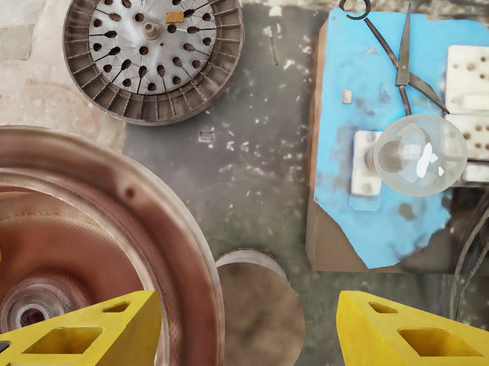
Tell me the sideways offset of the thin grey cable at pixel [453, 311] relative to the end effector. (Unit: millimeters)
Answer: right 178 mm
The surface at [192, 361] and the surface at [191, 51], which one is more close to the robot fingers?
Answer: the surface at [192, 361]
How far should the fingers shift up or down, in the wrist frame, to be in line with the dark metal scissors, in millimeters?
Answer: up 23 mm
need to line up on the surface at [387, 92], how much each way
(Unit: millimeters)
Answer: right 131 mm and up 19 mm
In which lateral direction, left or right, does the dark metal scissors sit relative to the gripper?
Answer: right
The thin grey cable at pixel [453, 311]: how far in front of the fingers, along the direction the hand points, in millimeters?
Answer: 131 mm
In the approach direction, what's the distance between the fingertips and the surface at [387, 92], in millimeters?
Answer: 234 mm
Still short of the dark metal scissors after the jaws advance 400 mm straight ahead? (Y/N)
Answer: N
